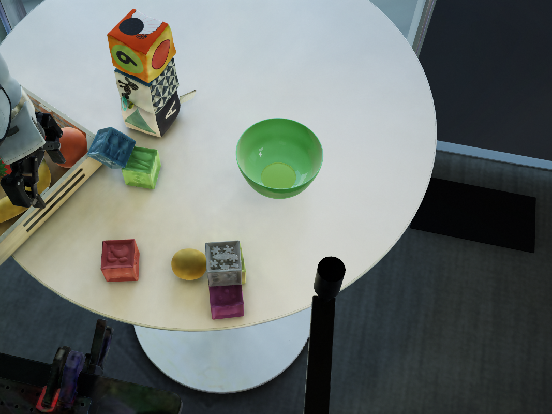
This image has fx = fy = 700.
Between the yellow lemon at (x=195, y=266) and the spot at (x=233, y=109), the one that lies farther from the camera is the spot at (x=233, y=109).
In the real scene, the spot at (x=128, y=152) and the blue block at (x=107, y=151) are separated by 4 cm, point to point.
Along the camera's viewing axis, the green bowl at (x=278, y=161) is 132 cm out.
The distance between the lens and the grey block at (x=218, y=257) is 110 cm.
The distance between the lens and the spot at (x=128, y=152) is 124 cm.
